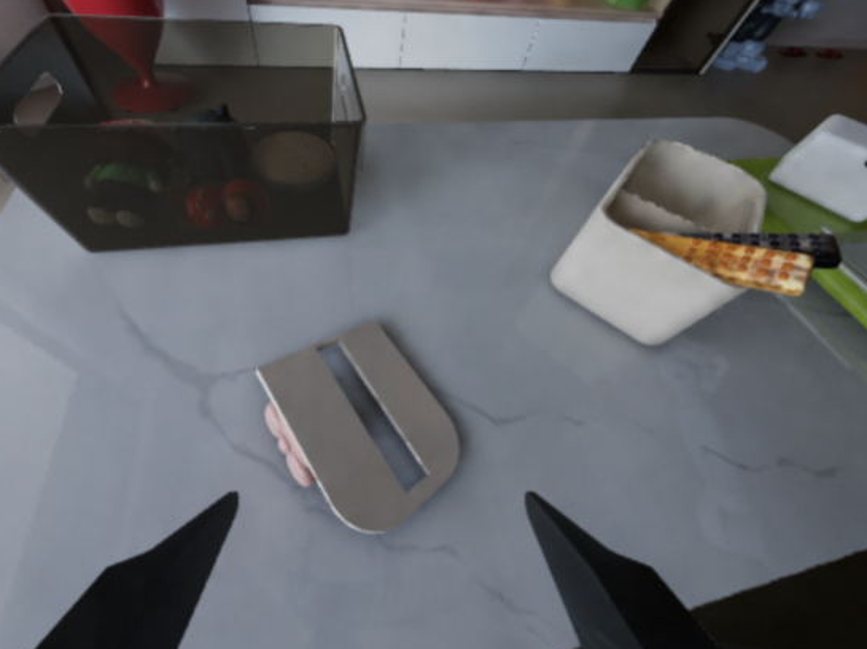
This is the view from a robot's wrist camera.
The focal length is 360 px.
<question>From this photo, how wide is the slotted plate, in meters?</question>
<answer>0.120 metres</answer>
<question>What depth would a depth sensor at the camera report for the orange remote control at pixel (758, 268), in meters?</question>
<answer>0.269 metres</answer>
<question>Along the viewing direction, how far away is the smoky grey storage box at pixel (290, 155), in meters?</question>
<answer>0.299 metres</answer>
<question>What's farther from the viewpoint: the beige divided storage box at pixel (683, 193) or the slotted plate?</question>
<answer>the beige divided storage box</answer>
